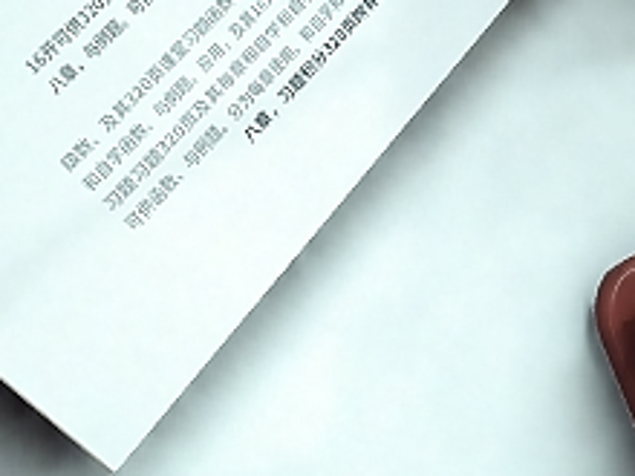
In the actual world, pixel x=217, y=263 is how far from pixel x=393, y=261? About 4.2 centimeters.
What's farther from the viewpoint: pixel x=217, y=263 or pixel x=414, y=333? Pixel x=414, y=333.
what depth is pixel x=246, y=278 at About 11.4 centimeters.
Distance of pixel x=350, y=113 relative to pixel x=393, y=388? About 4.7 centimeters.
Quick check: how far is pixel x=4, y=451 from pixel x=414, y=333? About 5.9 centimeters.
the depth at pixel x=393, y=388? About 14.7 centimeters.
Figure out the depth difference between pixel x=393, y=261 and the closer pixel x=4, y=451 About 2.1 centimeters.
I'd like the distance from the camera to pixel x=350, y=113. About 11.9 centimeters.
